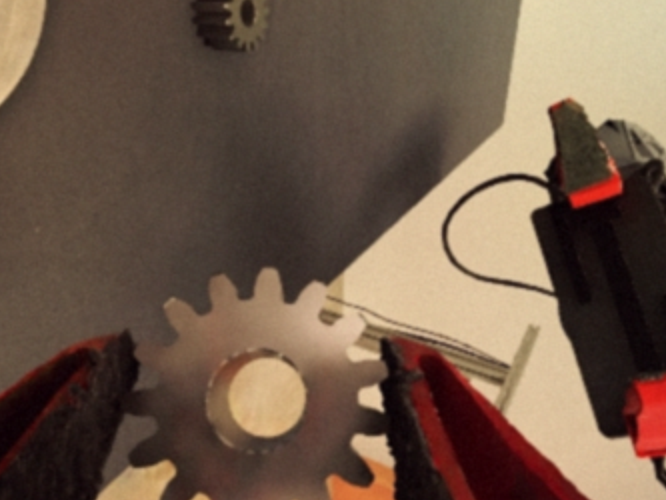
> Looking at this photo, is the planetary gear seen at (199, 443) or the surface at (17, 141) farther from where the picture was taken? Reply in plain English.
Probably the surface at (17, 141).
> Work out how far the planetary gear seen at (199, 443) is from the surface at (475, 7). Reply in plain English.
Roughly 82.7 centimeters.
> Does the camera see the surface at (315, 385) from a shorter distance than the surface at (447, 23)?
yes
> The surface at (57, 435) is how far from the camera? Reply in plain English.
It's roughly 6.3 centimeters from the lens.
> I'd like to know which is nearer the camera: the surface at (475, 7) or the surface at (359, 111). Reply in plain English.
The surface at (359, 111), I think.
> Between the surface at (49, 75) and the surface at (57, 435), what's the distance? Reply in plain English.
I'd say 22.8 centimeters.
> how far is the surface at (359, 111) from the surface at (17, 141) in real life
Reply in plain English.
Approximately 35.0 centimeters.
